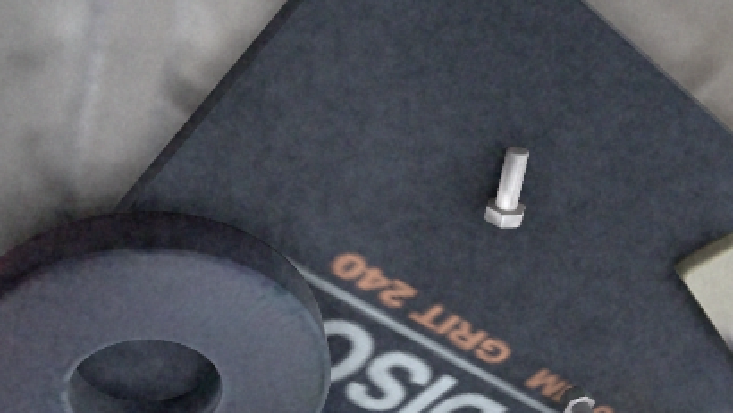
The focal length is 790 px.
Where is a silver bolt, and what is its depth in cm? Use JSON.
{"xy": [512, 215], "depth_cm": 19.1}
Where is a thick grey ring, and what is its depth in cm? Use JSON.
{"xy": [109, 276], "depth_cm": 18.0}
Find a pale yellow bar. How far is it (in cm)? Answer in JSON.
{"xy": [717, 276], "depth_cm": 21.7}
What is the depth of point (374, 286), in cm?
21.2
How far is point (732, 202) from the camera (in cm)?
20.9
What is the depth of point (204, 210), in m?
0.189
